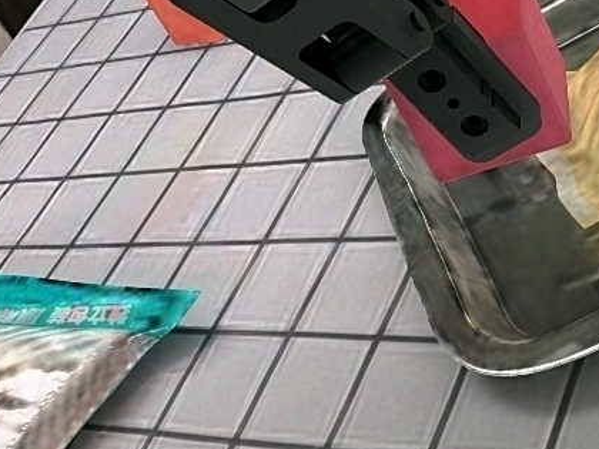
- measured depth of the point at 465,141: 30 cm
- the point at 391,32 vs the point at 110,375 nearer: the point at 391,32
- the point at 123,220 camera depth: 59 cm
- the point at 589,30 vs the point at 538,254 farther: the point at 589,30
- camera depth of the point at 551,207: 45 cm
